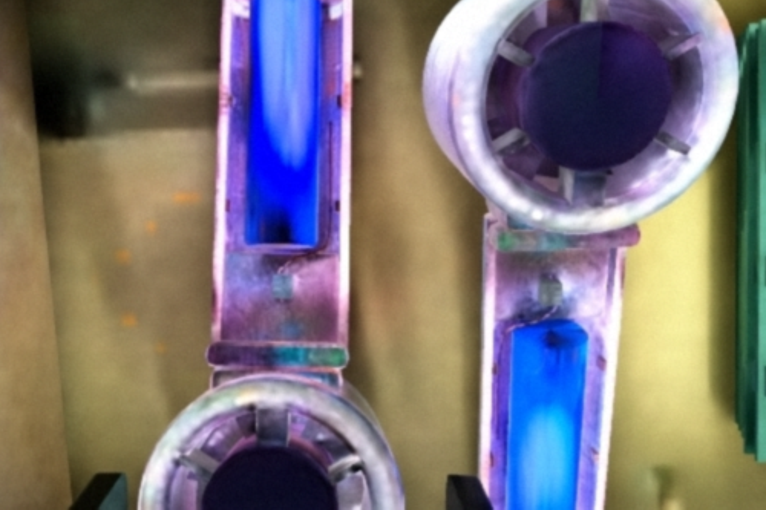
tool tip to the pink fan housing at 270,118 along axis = 2.1 centimeters
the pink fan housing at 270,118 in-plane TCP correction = left 0.5 centimeters, then up 8.8 centimeters
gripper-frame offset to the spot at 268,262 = left 0.6 centimeters, then up 5.1 centimeters, then forward 2.7 centimeters
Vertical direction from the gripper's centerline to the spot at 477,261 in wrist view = up
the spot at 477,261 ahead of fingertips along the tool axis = 4.8 centimeters
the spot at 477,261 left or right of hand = right
